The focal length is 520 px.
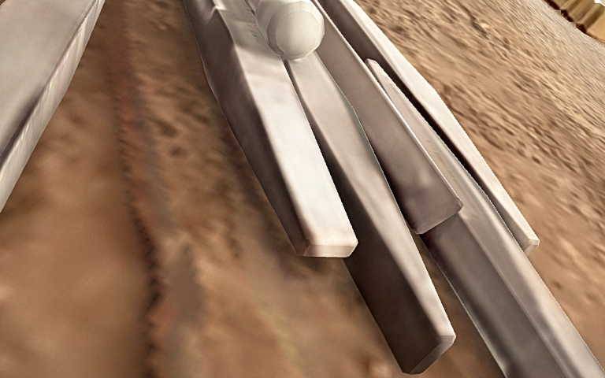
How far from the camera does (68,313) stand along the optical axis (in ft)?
0.30

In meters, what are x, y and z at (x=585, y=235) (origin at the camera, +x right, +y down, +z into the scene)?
(0.118, 0.020, 0.217)

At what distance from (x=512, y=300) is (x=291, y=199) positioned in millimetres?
60

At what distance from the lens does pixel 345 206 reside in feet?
0.45

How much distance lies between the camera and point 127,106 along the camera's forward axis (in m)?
0.15

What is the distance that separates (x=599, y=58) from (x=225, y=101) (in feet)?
1.96

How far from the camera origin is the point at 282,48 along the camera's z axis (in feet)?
0.55

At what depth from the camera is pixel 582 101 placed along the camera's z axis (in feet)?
1.31

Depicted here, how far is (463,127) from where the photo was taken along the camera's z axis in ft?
0.82

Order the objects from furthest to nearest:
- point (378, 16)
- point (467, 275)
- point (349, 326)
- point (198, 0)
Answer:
point (378, 16)
point (198, 0)
point (467, 275)
point (349, 326)

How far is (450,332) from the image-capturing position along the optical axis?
11.0 cm

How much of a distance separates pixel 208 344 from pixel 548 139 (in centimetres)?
25.5

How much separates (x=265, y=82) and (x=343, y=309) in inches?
2.78

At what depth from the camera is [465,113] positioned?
10.49 inches

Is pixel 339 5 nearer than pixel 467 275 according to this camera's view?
No

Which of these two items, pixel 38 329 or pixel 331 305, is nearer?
pixel 38 329

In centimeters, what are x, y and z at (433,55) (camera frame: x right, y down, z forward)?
(8.1, -8.2, 32.0)
